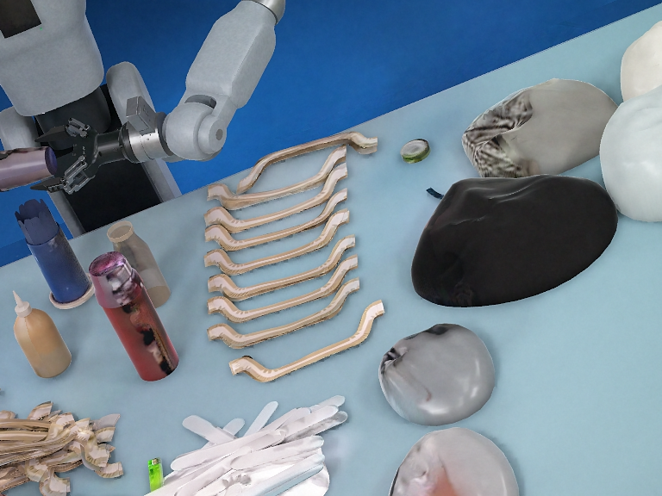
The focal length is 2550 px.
Estimate the camera's range to the point at x=5, y=171.
4.26 metres
Estimate the camera's range to the handle at x=224, y=335.
4.30 metres
Estimate the camera's range to the black cloth at x=507, y=221.
4.17 metres
